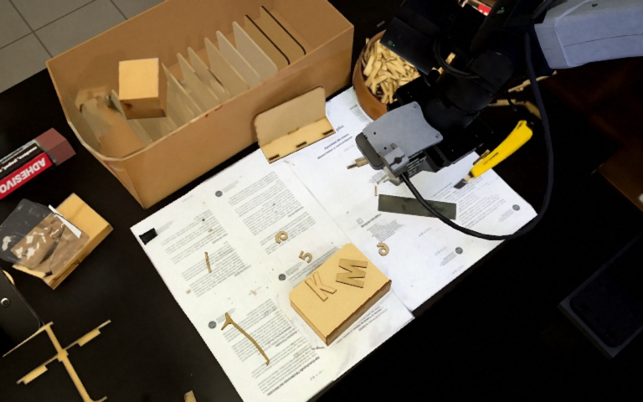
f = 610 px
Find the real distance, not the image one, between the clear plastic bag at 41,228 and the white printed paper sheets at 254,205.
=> That's roughly 0.245 m.
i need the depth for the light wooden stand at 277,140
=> 0.813 m from the camera.
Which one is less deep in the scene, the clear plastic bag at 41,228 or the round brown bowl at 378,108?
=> The clear plastic bag is nearer the lens.
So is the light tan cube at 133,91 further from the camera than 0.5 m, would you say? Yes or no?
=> Yes.
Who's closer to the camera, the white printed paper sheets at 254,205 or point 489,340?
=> The white printed paper sheets at 254,205, by the look of it.
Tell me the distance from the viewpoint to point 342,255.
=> That's 0.718 m.
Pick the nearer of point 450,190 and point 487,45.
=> That would be point 487,45.
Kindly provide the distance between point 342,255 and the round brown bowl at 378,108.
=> 0.204 m
